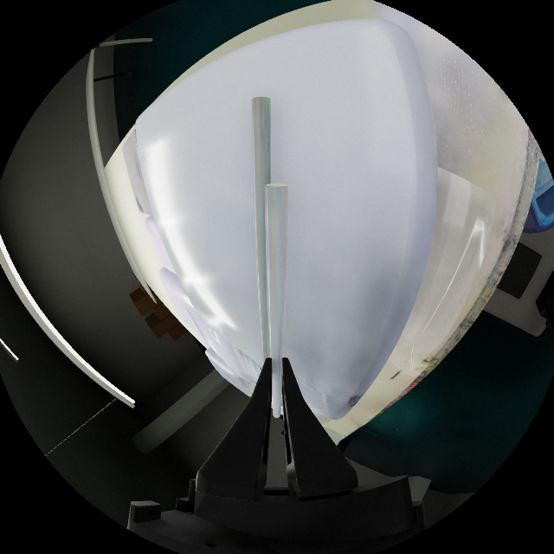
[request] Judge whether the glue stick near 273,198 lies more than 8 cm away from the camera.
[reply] no
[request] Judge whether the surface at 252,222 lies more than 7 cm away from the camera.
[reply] yes
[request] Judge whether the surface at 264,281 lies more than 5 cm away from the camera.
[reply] yes
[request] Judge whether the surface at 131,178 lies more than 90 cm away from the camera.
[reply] no
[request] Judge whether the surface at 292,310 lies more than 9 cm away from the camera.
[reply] yes
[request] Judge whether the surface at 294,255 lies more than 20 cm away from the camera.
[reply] no
